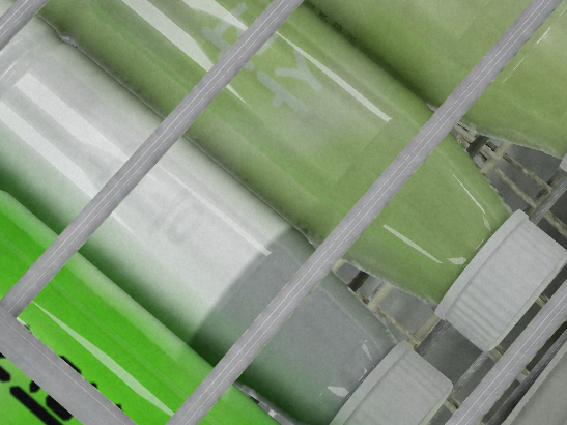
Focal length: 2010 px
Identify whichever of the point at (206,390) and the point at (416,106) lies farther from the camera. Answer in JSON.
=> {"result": "point at (416,106)"}
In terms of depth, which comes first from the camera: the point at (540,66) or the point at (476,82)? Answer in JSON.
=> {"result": "point at (476,82)"}
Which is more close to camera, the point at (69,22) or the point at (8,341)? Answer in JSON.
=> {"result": "point at (8,341)"}
